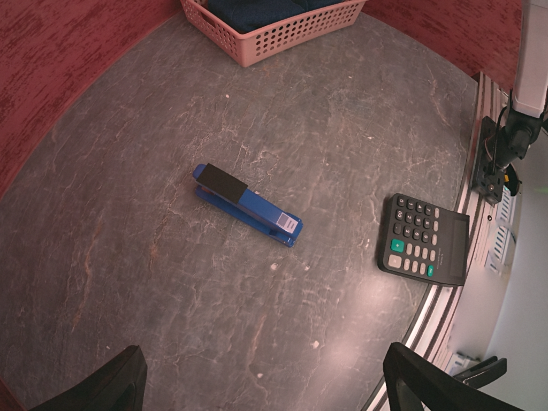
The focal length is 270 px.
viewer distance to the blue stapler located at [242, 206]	32 centimetres
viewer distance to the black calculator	35 centimetres
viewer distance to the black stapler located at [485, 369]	27 centimetres
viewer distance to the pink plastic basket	42 centimetres
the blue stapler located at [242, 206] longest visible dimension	15 centimetres
